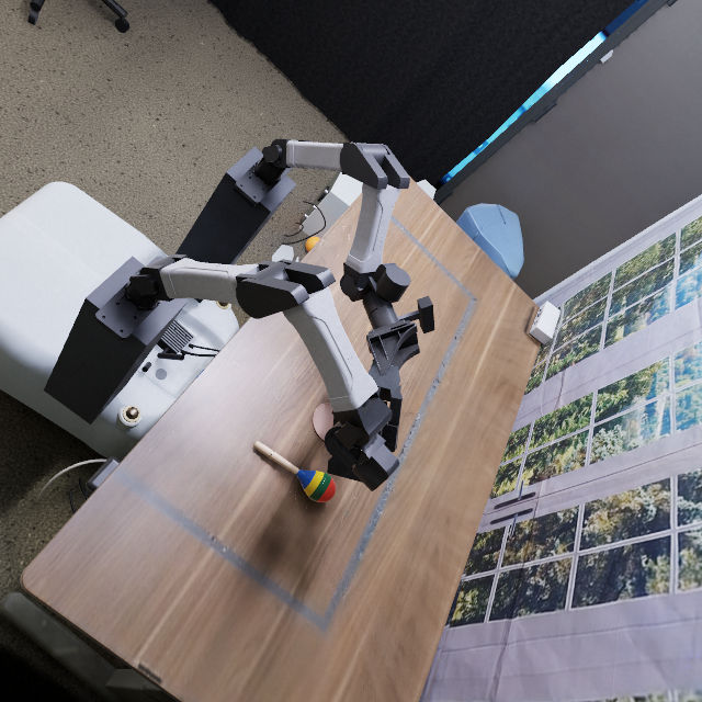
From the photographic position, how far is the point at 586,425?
1351 mm

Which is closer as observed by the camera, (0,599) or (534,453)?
(534,453)

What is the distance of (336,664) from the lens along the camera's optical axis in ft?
3.551

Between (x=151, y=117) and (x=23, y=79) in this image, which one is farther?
(x=151, y=117)

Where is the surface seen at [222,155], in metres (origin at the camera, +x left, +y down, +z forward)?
(0.569, -0.864, 2.614)

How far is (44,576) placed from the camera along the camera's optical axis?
35.04 inches

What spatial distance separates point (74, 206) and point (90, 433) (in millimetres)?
653

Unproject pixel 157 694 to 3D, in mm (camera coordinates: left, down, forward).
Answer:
(418, 743, 1279)

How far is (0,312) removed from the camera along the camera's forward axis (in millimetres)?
1476

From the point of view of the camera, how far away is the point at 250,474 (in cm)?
114.0

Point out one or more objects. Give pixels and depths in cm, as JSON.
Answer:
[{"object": "striped maraca", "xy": [319, 493], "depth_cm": 115.0}, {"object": "white box", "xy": [551, 313], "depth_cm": 187.7}]

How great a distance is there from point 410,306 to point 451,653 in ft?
2.728

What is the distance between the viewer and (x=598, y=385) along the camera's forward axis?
141.3 centimetres

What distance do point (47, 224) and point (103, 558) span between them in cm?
107.1

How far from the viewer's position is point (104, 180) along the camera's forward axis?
223.1 cm

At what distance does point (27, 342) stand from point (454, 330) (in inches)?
43.86

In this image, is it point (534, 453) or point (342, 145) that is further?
point (534, 453)

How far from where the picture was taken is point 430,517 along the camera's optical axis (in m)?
1.340
